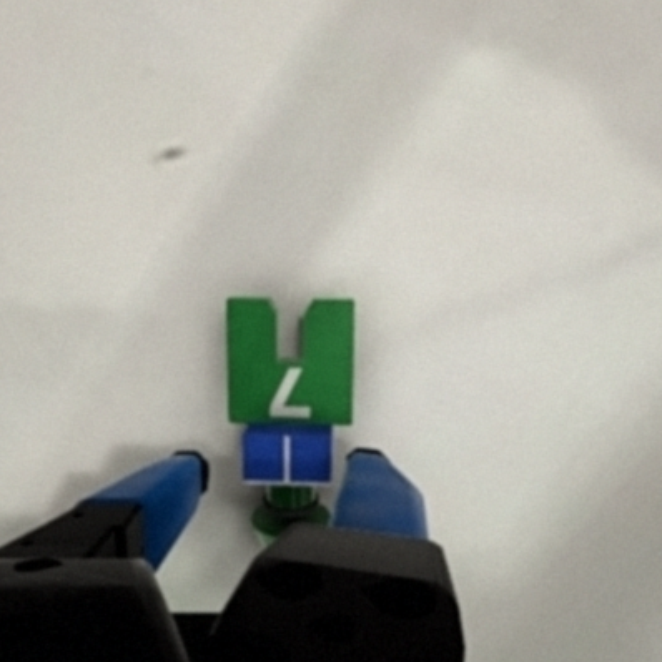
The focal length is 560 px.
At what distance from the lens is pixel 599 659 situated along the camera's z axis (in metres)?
0.170

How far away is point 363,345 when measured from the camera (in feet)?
0.507

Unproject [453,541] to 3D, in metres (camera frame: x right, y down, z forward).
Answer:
(0.035, 0.061, 0.164)

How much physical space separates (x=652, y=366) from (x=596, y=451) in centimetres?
2.8

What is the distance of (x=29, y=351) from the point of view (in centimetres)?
15.7

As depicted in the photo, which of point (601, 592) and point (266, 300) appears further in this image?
point (601, 592)

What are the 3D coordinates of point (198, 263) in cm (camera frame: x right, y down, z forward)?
(-3.6, -1.8, 15.2)

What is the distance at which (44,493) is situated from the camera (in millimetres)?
165

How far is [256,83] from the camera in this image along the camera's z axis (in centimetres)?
14.3

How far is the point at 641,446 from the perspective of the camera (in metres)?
0.158

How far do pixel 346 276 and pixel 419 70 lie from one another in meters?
0.055

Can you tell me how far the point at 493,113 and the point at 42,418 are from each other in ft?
0.489

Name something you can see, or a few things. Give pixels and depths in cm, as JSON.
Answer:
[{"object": "green blue toy", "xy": [320, 385], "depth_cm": 14.2}]

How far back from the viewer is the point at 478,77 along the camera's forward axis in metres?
0.142

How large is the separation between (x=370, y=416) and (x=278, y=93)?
0.090 m

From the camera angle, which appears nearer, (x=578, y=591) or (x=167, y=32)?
(x=167, y=32)

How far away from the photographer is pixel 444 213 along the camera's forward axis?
0.485 feet

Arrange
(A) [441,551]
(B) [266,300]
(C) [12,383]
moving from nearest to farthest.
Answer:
1. (A) [441,551]
2. (B) [266,300]
3. (C) [12,383]
